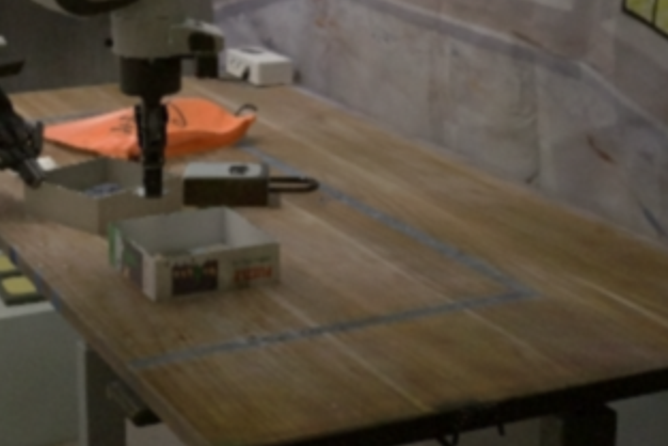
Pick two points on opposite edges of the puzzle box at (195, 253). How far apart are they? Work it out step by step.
Actual size ≈ 20.5 cm
Endpoints: (113, 265), (279, 242)
Apparent size = √((279 − 113)² + (265 − 242)²) = 168 px
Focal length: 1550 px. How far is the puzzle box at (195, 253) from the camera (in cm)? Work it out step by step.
Depth = focal length × actual size ÷ apparent size = 1550 × 20.5 ÷ 168 = 189.1 cm
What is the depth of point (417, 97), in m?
2.40
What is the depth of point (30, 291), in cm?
333.8
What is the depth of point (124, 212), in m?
2.00
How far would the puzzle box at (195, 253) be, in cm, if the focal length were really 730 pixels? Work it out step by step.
Depth = focal length × actual size ÷ apparent size = 730 × 20.5 ÷ 168 = 89.1 cm
